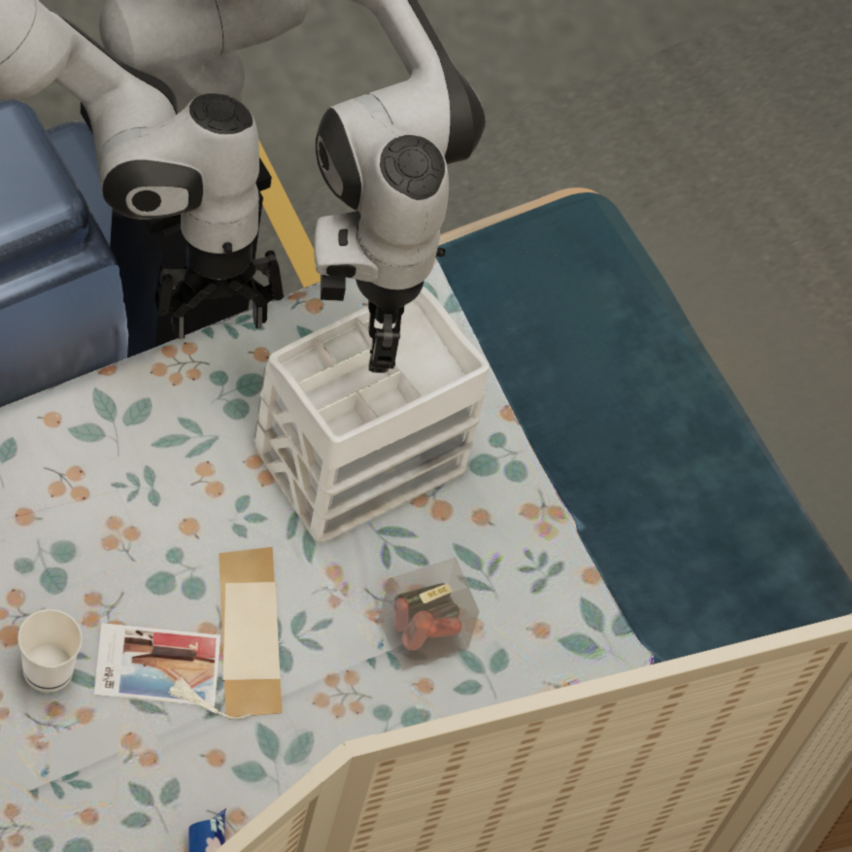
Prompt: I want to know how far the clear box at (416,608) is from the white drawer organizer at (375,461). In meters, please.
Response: ~0.19 m

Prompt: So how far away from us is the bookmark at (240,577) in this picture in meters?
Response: ~3.85 m

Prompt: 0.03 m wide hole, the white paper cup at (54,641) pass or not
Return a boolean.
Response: false

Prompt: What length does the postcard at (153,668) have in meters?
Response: ~0.14 m

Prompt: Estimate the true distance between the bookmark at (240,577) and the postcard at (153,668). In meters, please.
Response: ~0.16 m

